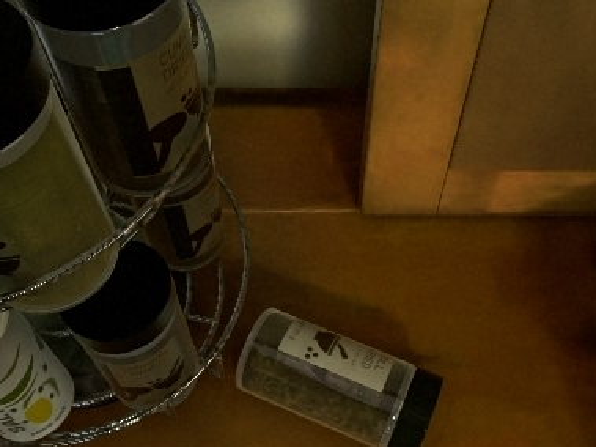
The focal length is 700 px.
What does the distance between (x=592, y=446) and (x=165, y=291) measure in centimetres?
22.4

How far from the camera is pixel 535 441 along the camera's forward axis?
0.345m

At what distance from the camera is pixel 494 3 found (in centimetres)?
28.9

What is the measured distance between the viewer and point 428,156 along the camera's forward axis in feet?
1.217

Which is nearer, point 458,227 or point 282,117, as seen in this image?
point 458,227

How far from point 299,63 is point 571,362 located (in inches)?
9.47

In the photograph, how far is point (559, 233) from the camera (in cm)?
40.8

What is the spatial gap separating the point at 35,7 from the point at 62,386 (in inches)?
7.86

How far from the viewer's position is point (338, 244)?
15.97 inches

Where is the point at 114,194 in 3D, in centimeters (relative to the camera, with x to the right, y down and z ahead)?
(-6.5, -1.0, 24.9)

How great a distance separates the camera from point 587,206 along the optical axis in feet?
1.332

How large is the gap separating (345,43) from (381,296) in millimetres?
160

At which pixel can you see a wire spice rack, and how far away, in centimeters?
[123, 232], 20.8 centimeters

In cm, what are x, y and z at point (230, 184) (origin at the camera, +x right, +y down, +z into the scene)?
(-4.1, -2.3, 42.9)

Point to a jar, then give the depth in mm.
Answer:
(128, 84), 196 mm

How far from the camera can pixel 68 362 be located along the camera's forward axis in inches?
14.15

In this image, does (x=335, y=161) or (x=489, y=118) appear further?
(x=335, y=161)

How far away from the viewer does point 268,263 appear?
1.310 feet
